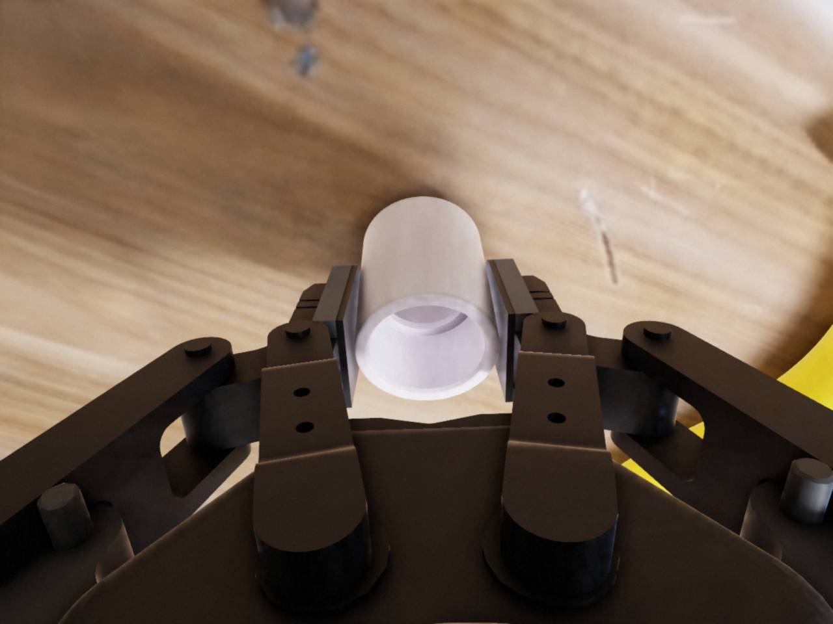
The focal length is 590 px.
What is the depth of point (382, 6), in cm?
13.7
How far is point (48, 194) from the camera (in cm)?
16.6
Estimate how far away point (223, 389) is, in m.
0.109
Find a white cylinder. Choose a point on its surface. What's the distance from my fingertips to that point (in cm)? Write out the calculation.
Where the fingertips would meet: at (424, 304), depth ≈ 15.6 cm
White cylinder: at (451, 349), depth ≈ 15.4 cm
Forward = object depth - fingertip depth = 15.4 - 15.6 = -0.2 cm
Right of the fingertips ≈ 0.7 cm
Down from the fingertips ≈ 1.2 cm
Distance = √(forward² + right² + down²) = √((-0.2)² + 0.7² + 1.2²) = 1.4 cm
